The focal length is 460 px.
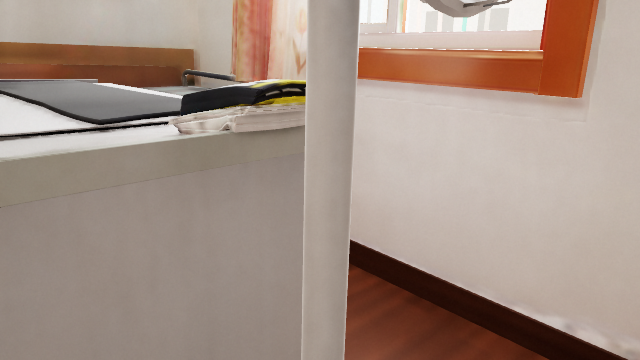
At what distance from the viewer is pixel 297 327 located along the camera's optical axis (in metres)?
0.63

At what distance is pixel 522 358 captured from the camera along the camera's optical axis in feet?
4.30

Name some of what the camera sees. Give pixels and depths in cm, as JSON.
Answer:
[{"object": "standing fan", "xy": [337, 133], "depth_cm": 28.2}, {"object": "window", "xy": [491, 56], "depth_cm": 126.0}]

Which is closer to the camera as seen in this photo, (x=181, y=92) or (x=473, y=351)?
(x=473, y=351)

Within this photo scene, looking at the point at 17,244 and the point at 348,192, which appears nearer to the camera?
the point at 348,192

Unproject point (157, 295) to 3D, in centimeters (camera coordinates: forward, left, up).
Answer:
(46.2, 16.3, -11.6)

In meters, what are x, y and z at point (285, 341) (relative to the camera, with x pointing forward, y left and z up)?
(0.617, 0.046, -0.216)

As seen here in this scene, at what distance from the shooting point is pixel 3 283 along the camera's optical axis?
14.22 inches

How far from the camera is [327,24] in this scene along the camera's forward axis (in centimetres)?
26.5

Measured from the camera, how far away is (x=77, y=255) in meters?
0.40

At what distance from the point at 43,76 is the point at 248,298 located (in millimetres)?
1890

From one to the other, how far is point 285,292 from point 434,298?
1102 millimetres

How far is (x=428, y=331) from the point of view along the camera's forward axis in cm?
142.5

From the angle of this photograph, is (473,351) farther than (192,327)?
Yes

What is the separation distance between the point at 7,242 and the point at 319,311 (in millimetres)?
249

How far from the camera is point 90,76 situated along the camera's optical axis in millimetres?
2098

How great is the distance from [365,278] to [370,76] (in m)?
0.75

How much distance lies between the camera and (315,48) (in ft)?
0.89
